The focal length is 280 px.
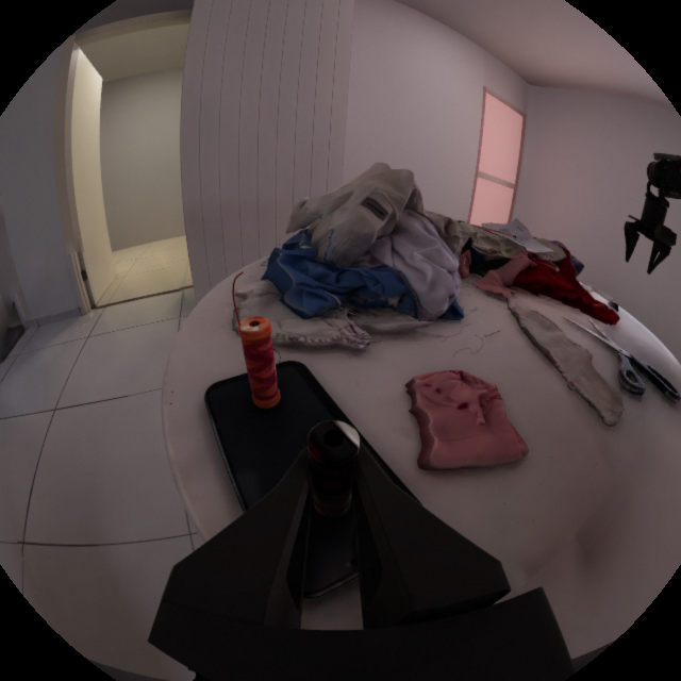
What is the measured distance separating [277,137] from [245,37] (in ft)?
2.206

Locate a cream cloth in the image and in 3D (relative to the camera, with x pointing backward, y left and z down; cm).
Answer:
[384, 189], at (-31.6, -5.6, -18.9)

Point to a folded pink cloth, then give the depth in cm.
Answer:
(476, 433), 16.3 cm

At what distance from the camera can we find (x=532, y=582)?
3.31 inches

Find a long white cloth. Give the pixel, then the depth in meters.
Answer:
[577,368], 0.240 meters

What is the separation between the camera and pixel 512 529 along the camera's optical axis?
0.115 meters

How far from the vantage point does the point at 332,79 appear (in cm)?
112.0

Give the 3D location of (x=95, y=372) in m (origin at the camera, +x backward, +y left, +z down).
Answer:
(-1.047, 1.259, 0.167)

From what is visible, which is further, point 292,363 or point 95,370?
point 95,370

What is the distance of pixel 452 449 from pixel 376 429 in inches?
2.08

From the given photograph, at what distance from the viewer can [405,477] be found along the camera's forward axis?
150 millimetres

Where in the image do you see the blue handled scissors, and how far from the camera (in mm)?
(625, 375), 218 mm

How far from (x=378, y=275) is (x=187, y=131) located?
1.460 m

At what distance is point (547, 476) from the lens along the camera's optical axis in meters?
0.141

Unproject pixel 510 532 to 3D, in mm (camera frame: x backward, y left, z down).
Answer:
(-113, -97, 110)

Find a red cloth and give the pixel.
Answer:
(547, 280)

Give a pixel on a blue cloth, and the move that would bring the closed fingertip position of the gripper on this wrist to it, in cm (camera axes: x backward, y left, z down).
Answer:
[324, 289], offset (-17.2, 1.3, -9.7)

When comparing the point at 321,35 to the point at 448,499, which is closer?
the point at 448,499

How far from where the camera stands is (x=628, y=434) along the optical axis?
6.25 inches

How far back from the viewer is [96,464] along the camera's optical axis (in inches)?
26.32

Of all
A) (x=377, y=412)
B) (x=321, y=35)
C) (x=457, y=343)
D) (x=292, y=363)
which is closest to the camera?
(x=377, y=412)

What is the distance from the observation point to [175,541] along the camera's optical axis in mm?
545

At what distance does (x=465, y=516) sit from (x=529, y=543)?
0.151 ft
